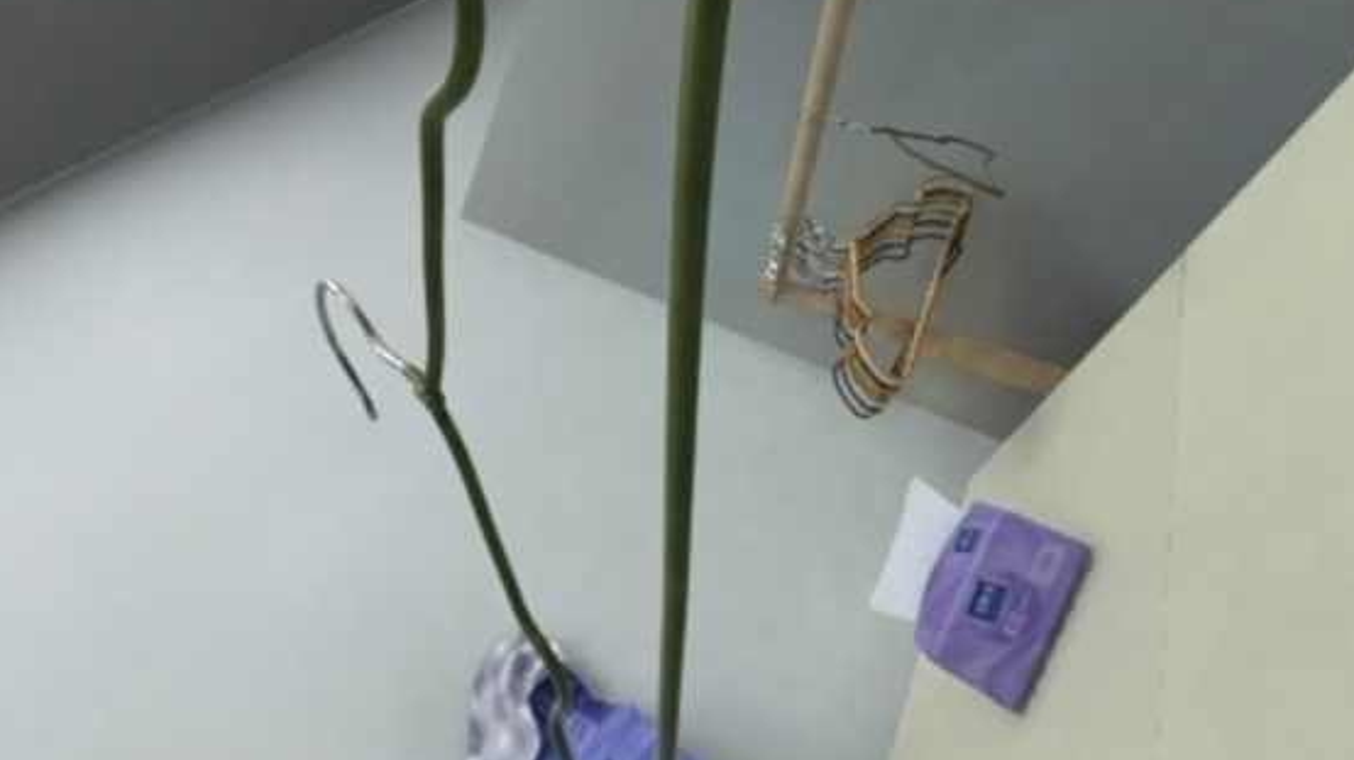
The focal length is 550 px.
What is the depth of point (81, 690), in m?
0.640
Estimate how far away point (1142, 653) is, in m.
0.277
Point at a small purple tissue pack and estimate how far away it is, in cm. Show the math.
Pixel: (947, 573)
Edges: (933, 662), (1004, 509)
Size in pixels = sqrt((1004 - 933)^2 + (662 - 509)^2) = 169 px
Real size ≈ 11.8 cm
Depth = focal length * real size / size in pixels = 550 * 11.8 / 169 = 38.4 cm
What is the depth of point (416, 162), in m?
1.294
